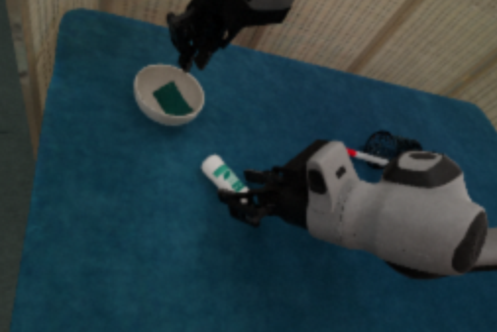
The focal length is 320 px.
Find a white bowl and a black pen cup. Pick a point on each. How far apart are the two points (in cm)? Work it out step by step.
White bowl: pixel (150, 77), depth ≈ 57.9 cm
Black pen cup: pixel (395, 138), depth ≈ 72.5 cm
Gap across the image ≈ 51.4 cm
Depth gap = 72.5 - 57.9 = 14.6 cm
Total distance = sqrt(gap across the image^2 + depth gap^2) = sqrt(51.4^2 + 14.6^2) = 53.4 cm
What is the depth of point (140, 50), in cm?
65.6
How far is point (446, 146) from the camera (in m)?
0.98
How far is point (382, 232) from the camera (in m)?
0.35
